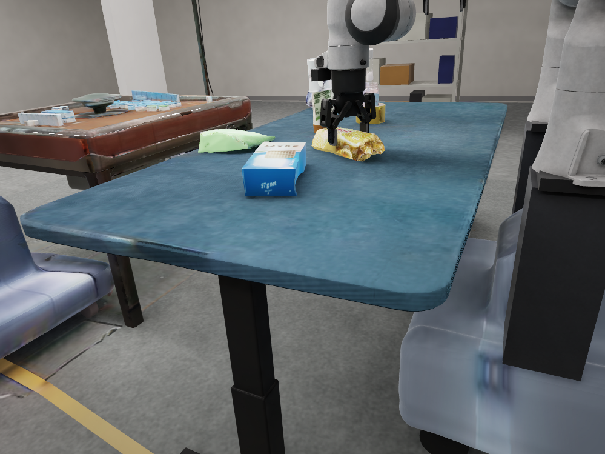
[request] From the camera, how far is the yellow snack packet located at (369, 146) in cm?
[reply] approximately 93.5 cm
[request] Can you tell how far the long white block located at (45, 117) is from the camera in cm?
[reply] approximately 181.6 cm
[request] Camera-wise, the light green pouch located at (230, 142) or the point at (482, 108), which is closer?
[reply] the light green pouch located at (230, 142)
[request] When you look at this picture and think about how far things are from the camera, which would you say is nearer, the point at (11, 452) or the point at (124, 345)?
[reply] the point at (11, 452)
